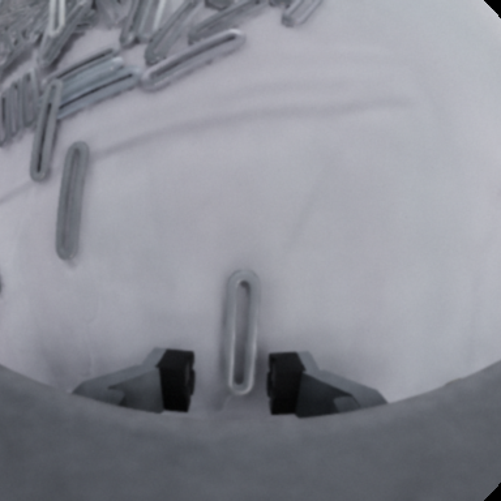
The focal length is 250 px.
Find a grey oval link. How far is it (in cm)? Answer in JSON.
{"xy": [244, 274], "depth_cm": 9.7}
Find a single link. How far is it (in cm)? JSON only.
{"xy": [30, 124], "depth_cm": 9.8}
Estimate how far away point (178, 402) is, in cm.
6.9
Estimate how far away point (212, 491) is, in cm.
2.0
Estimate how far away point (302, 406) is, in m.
0.065
